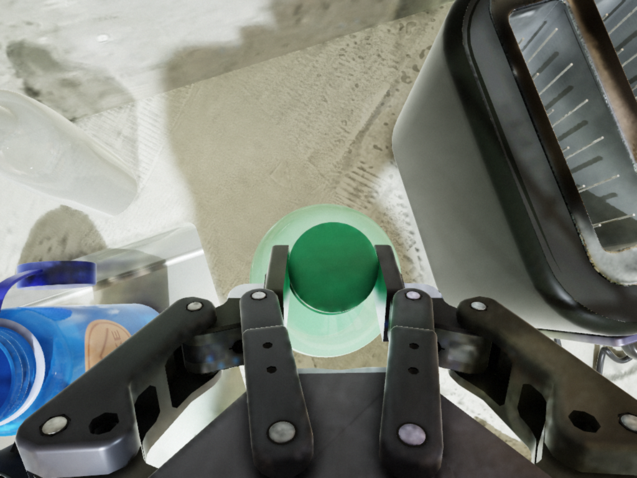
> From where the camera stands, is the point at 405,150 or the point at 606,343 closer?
point at 606,343
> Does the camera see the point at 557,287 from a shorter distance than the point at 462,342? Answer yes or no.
no
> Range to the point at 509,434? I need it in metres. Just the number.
0.40
